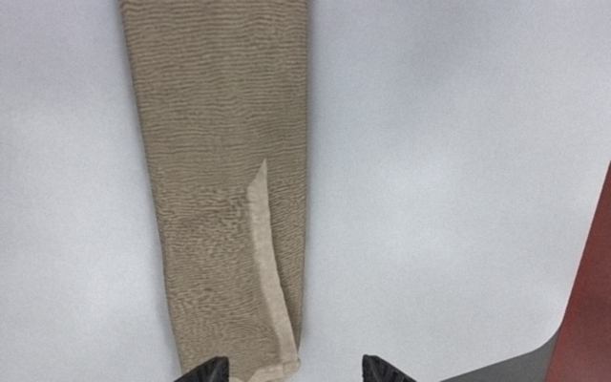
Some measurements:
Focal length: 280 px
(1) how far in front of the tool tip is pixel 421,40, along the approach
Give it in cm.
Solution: Approx. 12.0 cm
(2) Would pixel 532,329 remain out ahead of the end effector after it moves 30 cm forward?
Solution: No
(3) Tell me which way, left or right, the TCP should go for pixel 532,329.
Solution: Right
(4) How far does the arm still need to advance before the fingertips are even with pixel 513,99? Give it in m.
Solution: Approx. 0.140 m
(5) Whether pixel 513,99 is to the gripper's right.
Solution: Yes
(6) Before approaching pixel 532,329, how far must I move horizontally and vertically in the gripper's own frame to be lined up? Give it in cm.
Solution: Right: 24.8 cm / down: 15.1 cm
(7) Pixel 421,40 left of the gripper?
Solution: No
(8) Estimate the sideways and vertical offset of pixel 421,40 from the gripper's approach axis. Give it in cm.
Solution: Right: 7.6 cm / up: 12.0 cm
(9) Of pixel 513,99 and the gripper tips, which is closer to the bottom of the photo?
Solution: The gripper tips
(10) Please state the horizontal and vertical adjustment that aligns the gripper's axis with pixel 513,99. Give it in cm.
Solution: Right: 15.5 cm / up: 8.5 cm
